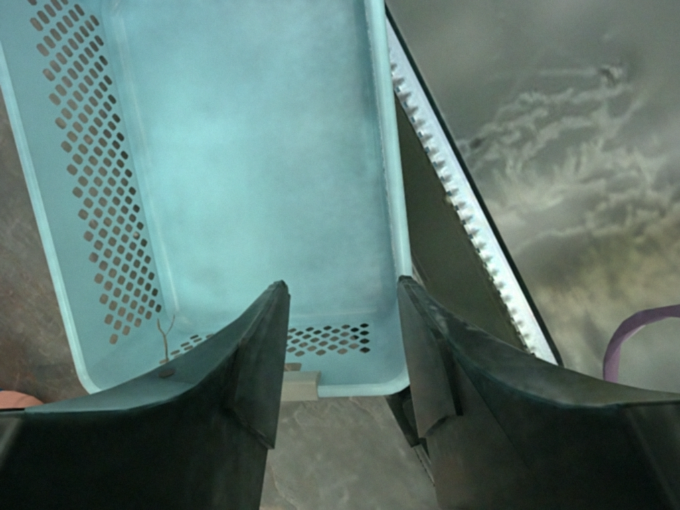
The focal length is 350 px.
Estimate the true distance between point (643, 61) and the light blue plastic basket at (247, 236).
about 30cm
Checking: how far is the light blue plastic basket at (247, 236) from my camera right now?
about 28cm
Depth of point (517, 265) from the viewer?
about 25cm
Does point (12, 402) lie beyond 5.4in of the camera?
yes
